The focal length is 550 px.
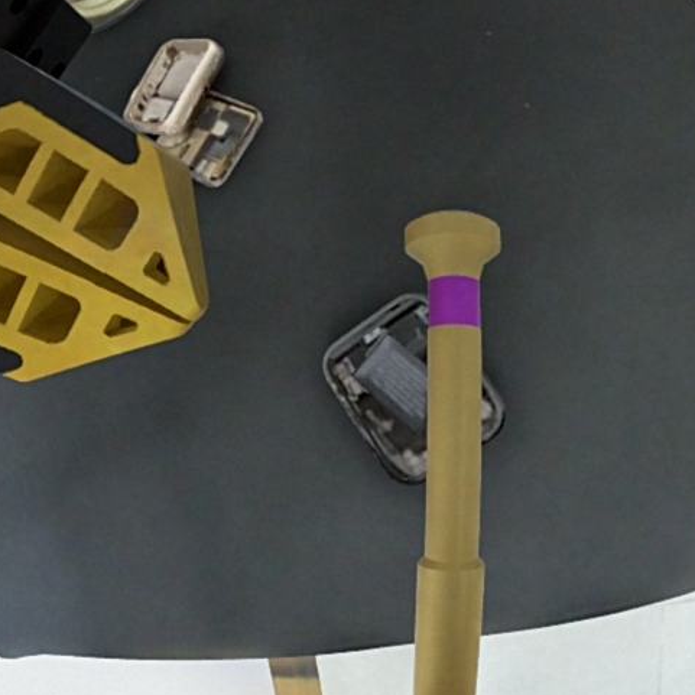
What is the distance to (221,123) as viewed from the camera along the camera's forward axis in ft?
0.594

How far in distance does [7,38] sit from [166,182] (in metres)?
0.066

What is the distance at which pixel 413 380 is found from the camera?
0.457ft

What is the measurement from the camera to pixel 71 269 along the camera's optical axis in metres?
0.098

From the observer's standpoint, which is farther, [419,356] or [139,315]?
[419,356]

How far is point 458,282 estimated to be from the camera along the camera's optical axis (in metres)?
0.074

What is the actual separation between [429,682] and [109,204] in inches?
4.12

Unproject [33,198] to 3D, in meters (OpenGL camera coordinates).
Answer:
(-0.058, 0.030, -0.089)

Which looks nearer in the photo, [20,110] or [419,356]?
[20,110]

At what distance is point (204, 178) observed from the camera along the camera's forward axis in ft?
0.593

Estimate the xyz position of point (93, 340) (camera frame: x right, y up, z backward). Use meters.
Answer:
(-0.051, 0.003, -0.102)

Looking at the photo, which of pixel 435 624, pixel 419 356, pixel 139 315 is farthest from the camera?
pixel 419 356

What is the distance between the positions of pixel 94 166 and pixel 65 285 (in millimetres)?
23

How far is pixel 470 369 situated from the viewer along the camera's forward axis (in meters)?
0.072

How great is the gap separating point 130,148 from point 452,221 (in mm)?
60

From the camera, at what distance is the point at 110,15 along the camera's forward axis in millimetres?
207

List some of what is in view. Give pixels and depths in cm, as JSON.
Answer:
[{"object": "beige smartwatch case", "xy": [194, 65], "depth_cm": 18.5}, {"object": "grey battery", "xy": [399, 396], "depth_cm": 14.0}]

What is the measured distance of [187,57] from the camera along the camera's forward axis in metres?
0.188
